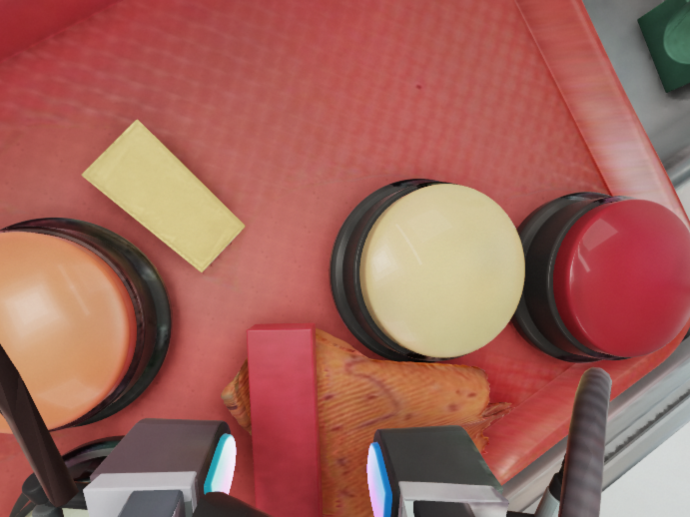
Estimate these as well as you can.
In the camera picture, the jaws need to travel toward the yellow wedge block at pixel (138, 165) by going up.
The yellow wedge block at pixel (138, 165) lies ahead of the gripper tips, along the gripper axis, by 4 centimetres.
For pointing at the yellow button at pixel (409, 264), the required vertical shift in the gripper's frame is up.
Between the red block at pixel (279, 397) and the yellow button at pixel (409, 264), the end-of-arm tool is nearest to the red block.
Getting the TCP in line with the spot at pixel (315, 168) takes 1 centimetre to the right and 9 centimetres up.
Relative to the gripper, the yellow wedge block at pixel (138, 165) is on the left.
